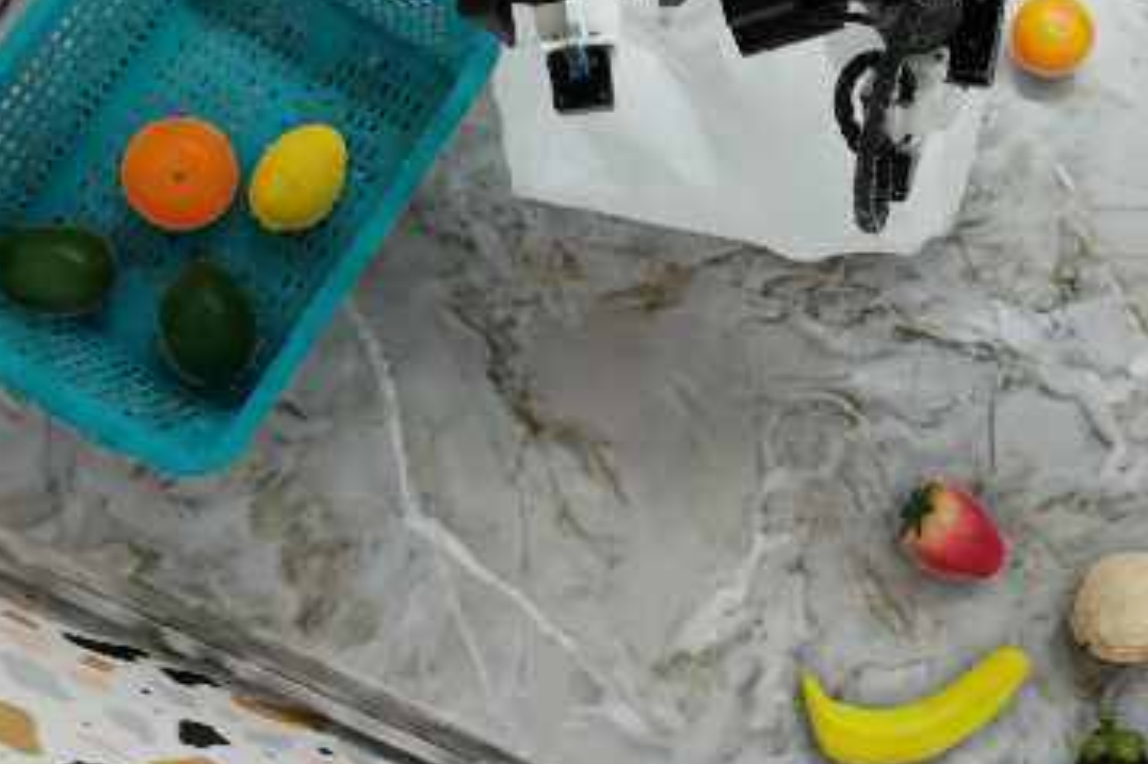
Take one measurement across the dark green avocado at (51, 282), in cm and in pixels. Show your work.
Actual span ≈ 6.0 cm
Endpoints: (51, 223), (51, 316)
Span in the image = 316 − 223 = 93 px
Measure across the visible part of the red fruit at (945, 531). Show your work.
Actual span ≈ 7.6 cm
Endpoints: (911, 497), (990, 576)
Span in the image = √((990 − 911)² + (576 − 497)²) = 112 px
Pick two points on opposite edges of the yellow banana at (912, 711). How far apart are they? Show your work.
Actual span ≈ 13.4 cm
Endpoints: (812, 726), (1006, 698)
Span in the image = √((1006 − 812)² + (726 − 698)²) = 196 px
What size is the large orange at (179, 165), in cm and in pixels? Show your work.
Actual span ≈ 7.3 cm
Endpoints: (179, 119), (179, 229)
Span in the image = 229 − 119 = 110 px
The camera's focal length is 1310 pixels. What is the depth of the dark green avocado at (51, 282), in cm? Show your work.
Depth = focal length × actual span ÷ span in the image = 1310 × 6.0 ÷ 93 = 84.5 cm
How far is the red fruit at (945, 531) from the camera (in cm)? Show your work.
Depth = focal length × actual span ÷ span in the image = 1310 × 7.6 ÷ 112 = 88.9 cm
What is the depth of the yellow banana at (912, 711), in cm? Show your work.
Depth = focal length × actual span ÷ span in the image = 1310 × 13.4 ÷ 196 = 89.6 cm
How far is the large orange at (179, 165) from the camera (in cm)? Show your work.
Depth = focal length × actual span ÷ span in the image = 1310 × 7.3 ÷ 110 = 86.9 cm
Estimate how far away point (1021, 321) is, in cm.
95.9
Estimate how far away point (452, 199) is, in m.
0.929
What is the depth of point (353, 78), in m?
0.932
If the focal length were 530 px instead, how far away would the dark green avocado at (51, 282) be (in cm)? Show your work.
Depth = focal length × actual span ÷ span in the image = 530 × 6.0 ÷ 93 = 34.2 cm
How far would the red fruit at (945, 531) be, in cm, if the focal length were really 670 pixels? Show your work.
Depth = focal length × actual span ÷ span in the image = 670 × 7.6 ÷ 112 = 45.5 cm
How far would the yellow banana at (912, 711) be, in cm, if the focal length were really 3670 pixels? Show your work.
Depth = focal length × actual span ÷ span in the image = 3670 × 13.4 ÷ 196 = 250.9 cm
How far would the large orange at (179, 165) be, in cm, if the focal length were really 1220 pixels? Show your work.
Depth = focal length × actual span ÷ span in the image = 1220 × 7.3 ÷ 110 = 81.0 cm
